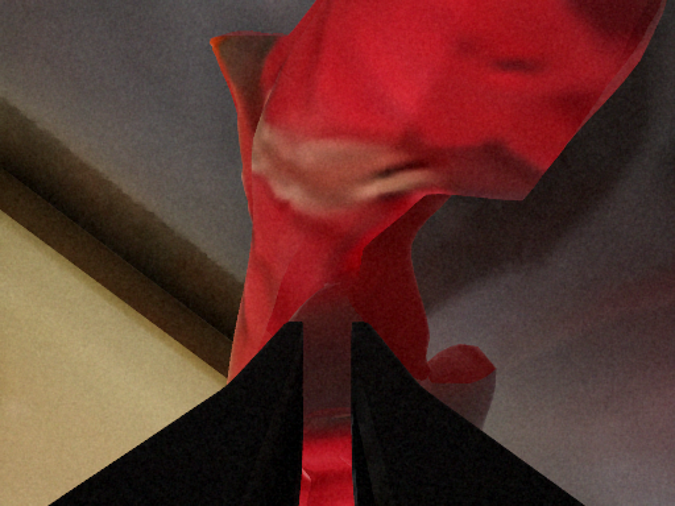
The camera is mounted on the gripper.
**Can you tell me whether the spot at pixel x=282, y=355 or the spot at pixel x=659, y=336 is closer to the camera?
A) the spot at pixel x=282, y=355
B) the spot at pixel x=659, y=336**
A

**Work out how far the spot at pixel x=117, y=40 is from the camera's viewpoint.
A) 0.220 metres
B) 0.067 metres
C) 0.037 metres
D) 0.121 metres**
A

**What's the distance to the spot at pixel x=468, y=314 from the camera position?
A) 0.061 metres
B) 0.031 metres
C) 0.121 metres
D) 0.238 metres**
D

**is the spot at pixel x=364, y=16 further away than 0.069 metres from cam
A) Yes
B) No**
A

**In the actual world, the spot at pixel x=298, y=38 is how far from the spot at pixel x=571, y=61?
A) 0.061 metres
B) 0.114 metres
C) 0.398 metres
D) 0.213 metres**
A

